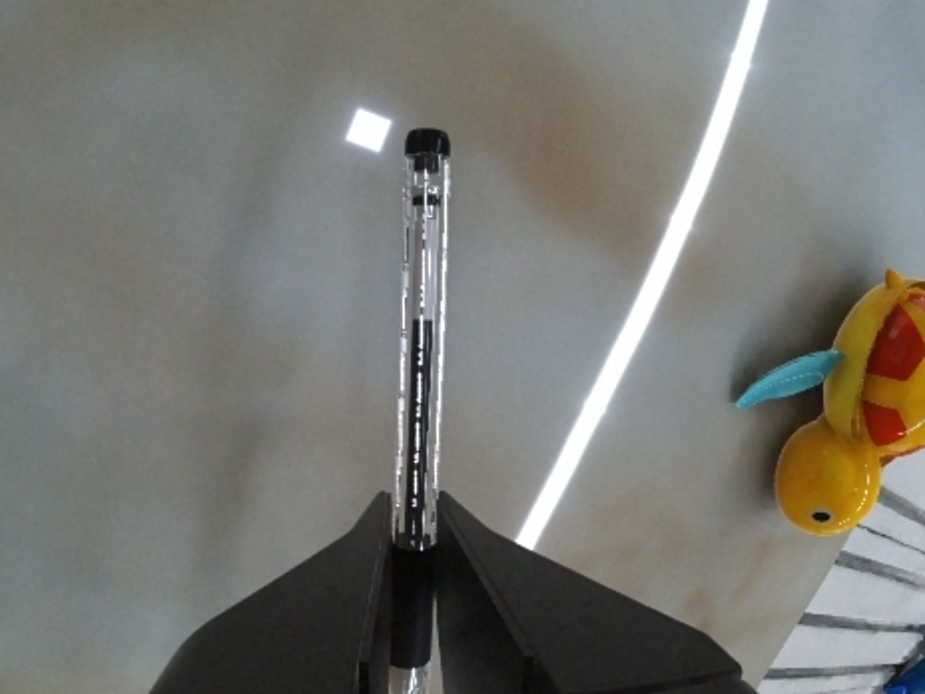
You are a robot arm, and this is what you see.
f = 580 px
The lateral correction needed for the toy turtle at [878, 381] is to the right.
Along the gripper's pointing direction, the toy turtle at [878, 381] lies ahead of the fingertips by 0.03 metres.
